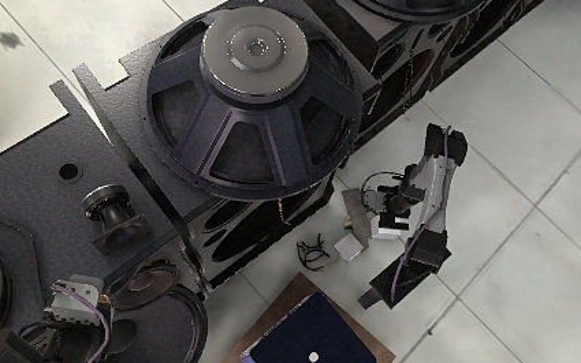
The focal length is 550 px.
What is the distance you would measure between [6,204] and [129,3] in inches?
55.23

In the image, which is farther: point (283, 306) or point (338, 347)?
point (283, 306)

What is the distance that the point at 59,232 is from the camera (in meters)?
1.03

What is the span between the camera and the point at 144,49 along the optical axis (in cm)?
117.0

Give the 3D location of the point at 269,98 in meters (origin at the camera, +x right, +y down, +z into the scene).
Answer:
(-0.036, -0.146, 0.961)

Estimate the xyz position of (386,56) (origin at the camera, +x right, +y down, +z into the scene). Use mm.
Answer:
(285, -373, 1595)

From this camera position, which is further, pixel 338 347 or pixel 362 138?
pixel 362 138

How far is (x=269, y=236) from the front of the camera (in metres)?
1.89

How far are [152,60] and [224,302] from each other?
3.141ft

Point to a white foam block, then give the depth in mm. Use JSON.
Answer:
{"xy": [350, 242], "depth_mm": 1866}

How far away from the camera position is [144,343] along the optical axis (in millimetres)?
1663

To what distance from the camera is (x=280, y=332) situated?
58.53 inches

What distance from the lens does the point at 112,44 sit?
2.14 m

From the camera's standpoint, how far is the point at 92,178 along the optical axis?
1.07 metres

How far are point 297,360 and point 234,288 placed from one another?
46.1 centimetres

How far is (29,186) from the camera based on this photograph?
105.4cm

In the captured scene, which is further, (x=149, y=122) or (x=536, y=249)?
(x=536, y=249)

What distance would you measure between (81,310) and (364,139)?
56.16 inches

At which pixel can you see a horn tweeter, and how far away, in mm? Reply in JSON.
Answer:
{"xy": [105, 206], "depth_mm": 985}
